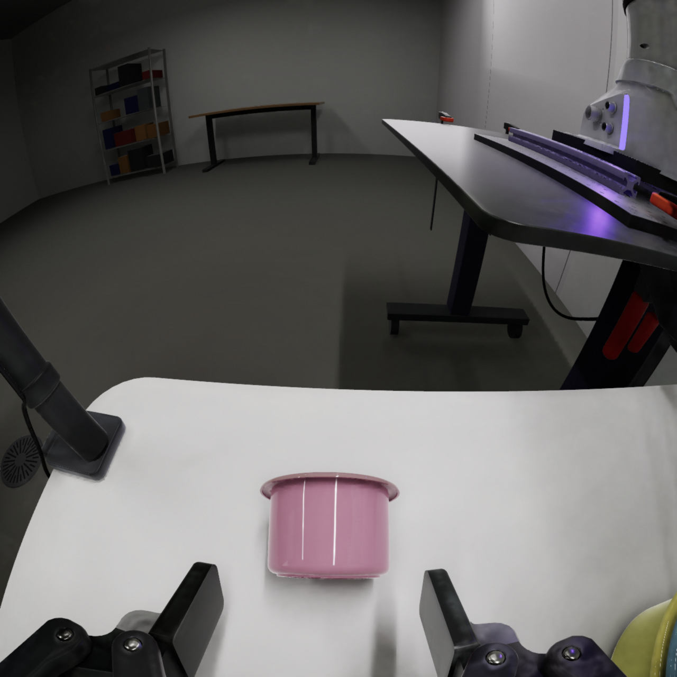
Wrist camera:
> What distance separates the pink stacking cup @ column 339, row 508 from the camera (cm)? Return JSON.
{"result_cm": 11.2}
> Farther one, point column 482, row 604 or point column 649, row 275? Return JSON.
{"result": "point column 649, row 275"}
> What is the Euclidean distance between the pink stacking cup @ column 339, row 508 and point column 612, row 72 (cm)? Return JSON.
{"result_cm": 168.1}
